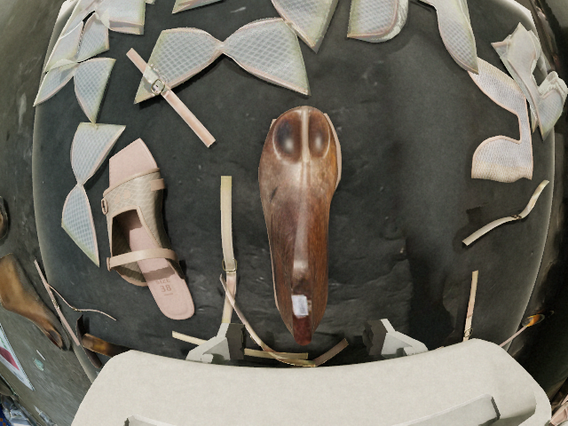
Looking at this photo, what's the depth of the thin strap at column 225, row 287?
Options: 293 mm | 2893 mm | 1348 mm | 628 mm
=> 293 mm
Report the depth value at the pink sandal at column 153, row 262.
Options: 292 mm | 148 mm | 411 mm | 208 mm
=> 292 mm
Depth to the surface at column 350, row 141, please.
Options: 97 mm | 162 mm | 271 mm
=> 271 mm
Depth of the surface at column 488, row 25 from the viewer?
Options: 910 mm | 452 mm | 224 mm | 111 mm
=> 224 mm
What depth would a depth sensor at the camera report for the surface at column 502, row 49?
Options: 117 mm | 59 mm | 229 mm | 30 mm
=> 229 mm
Depth to the surface at column 151, row 46, please.
Options: 246 mm | 141 mm | 432 mm
=> 246 mm
